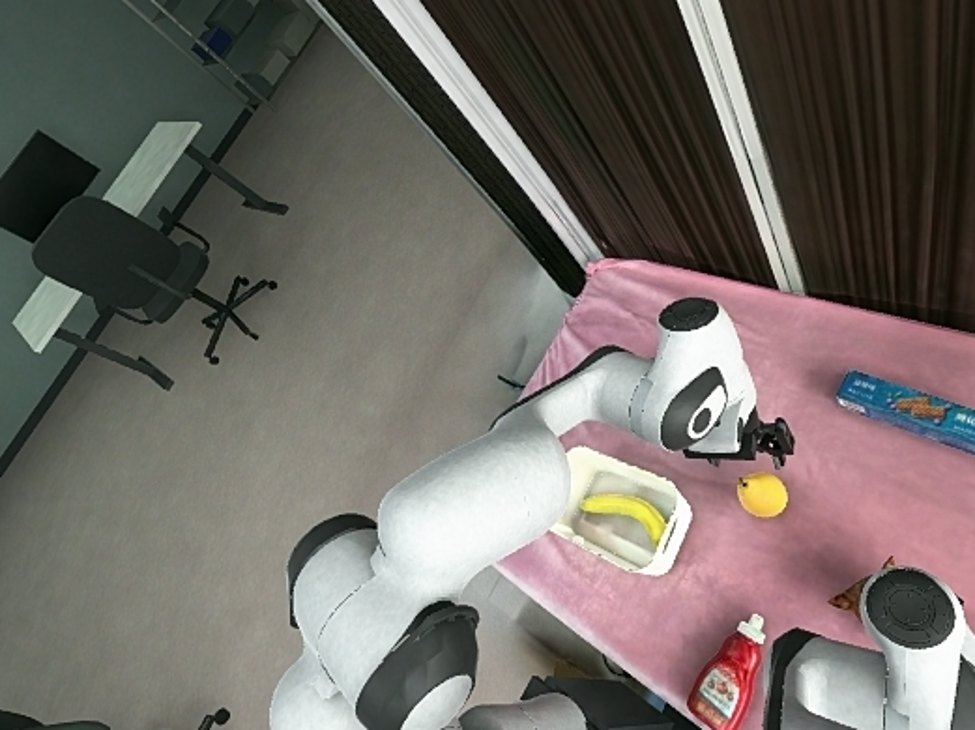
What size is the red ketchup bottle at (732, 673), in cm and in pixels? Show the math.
Physical span ≈ 13.7 cm
Edge pixels: (707, 723), (750, 638)
Span in pixels = √((750 - 707)² + (723 - 638)²) = 95 px
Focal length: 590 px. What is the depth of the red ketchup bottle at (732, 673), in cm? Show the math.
Depth = focal length × physical span / span in pixels = 590 × 13.7 / 95 = 85.1 cm
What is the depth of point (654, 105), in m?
0.91
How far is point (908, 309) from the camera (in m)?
1.10
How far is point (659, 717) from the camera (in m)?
1.19
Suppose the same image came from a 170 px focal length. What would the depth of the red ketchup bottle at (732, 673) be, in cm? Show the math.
Depth = focal length × physical span / span in pixels = 170 × 13.7 / 95 = 24.5 cm
